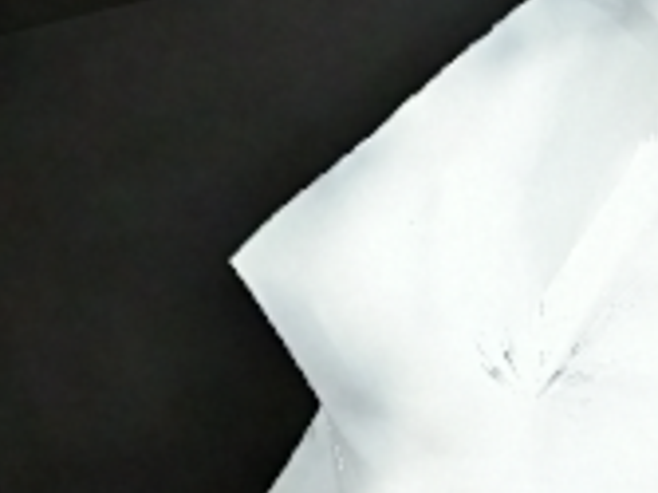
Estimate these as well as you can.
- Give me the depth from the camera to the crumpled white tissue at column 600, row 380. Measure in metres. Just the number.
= 0.210
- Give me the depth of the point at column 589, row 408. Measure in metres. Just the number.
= 0.211
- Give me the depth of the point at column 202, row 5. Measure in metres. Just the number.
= 0.214
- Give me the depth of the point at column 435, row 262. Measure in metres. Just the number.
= 0.203
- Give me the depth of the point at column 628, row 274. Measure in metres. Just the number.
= 0.205
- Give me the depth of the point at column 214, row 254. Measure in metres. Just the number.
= 0.227
